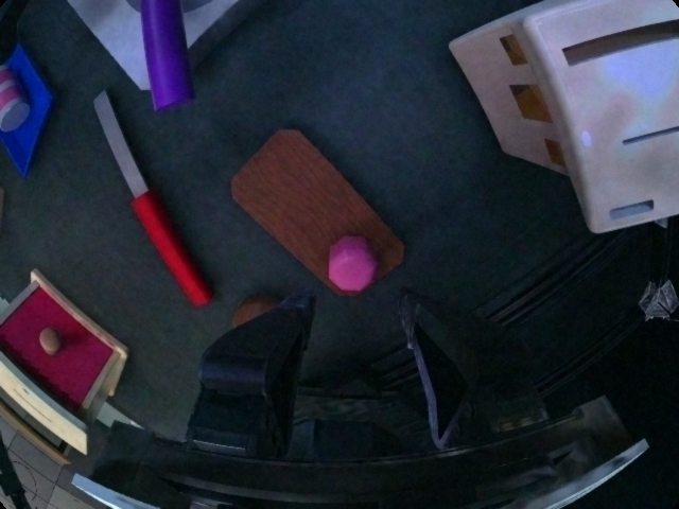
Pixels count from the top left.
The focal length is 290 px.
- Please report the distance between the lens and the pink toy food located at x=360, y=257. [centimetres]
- Somewhere near 15.4 centimeters.
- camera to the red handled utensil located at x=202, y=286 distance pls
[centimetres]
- That's 18.4 centimeters.
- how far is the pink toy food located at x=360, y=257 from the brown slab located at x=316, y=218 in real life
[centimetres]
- Approximately 3.6 centimeters.
